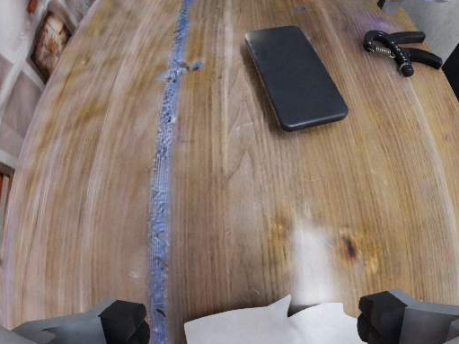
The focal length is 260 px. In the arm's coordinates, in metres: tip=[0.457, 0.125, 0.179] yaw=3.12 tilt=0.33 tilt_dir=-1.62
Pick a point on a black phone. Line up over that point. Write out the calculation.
Black phone: pixel (288, 70)
Where the gripper would land: (252, 288)
Error right in the image ≈ 0.051 m
Error up in the image ≈ 0.239 m
Image right, in the arm's axes = (cos(yaw), sin(yaw)) = (cos(3.12), sin(3.12)) = (-1.000, 0.022)
Image up, in the arm's axes = (-sin(yaw), cos(yaw)) = (-0.022, -1.000)
Move = error right · image right + error up · image up = 0.051 · (-1.000, 0.022) + 0.239 · (-0.022, -1.000) = (-0.056, -0.238) m
Target = tip + move = (0.457, 0.125) + (-0.056, -0.238) = (0.401, -0.113) m
Length of the move = √((-0.056)² + (-0.238)²) = 0.244 m
Already lined up (within 0.02 m)? 0.244 ≥ 0.02, so no
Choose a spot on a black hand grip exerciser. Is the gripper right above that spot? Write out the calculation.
Black hand grip exerciser: pixel (404, 57)
Where the gripper would land: (252, 288)
Error right in the image ≈ 0.254 m
Error up in the image ≈ 0.303 m
Image right, in the arm's axes = (cos(yaw), sin(yaw)) = (cos(3.12), sin(3.12)) = (-1.000, 0.022)
Image up, in the arm's axes = (-sin(yaw), cos(yaw)) = (-0.022, -1.000)
Move = error right · image right + error up · image up = 0.254 · (-1.000, 0.022) + 0.303 · (-0.022, -1.000) = (-0.261, -0.297) m
Target = tip + move = (0.457, 0.125) + (-0.261, -0.297) = (0.196, -0.172) m
Length of the move = √((-0.261)² + (-0.297)²) = 0.395 m
Lined up (within 0.02 m)? 0.395 ≥ 0.02, so no
